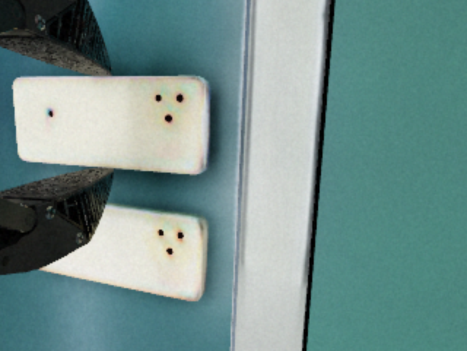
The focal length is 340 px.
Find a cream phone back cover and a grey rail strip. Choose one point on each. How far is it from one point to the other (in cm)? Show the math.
Cream phone back cover: pixel (175, 116), depth ≈ 17.3 cm
Grey rail strip: pixel (267, 202), depth ≈ 17.9 cm
Gap in the image plane ≈ 6.5 cm
Depth gap = 17.9 - 17.3 = 0.6 cm
Distance = √(gap in the image plane² + depth gap²) = √(6.5² + 0.6²) = 6.5 cm
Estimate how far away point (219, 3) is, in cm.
17.2
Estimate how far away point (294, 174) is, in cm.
17.3
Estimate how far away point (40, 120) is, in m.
0.198
